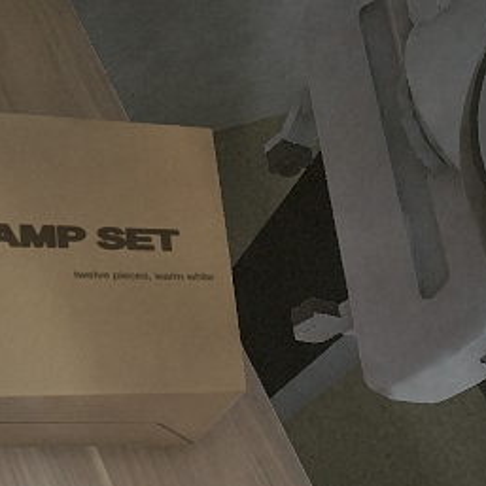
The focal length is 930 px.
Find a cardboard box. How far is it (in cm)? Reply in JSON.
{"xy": [118, 235], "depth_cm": 45.7}
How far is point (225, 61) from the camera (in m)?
1.497
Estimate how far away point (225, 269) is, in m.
0.467
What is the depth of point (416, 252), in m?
0.369
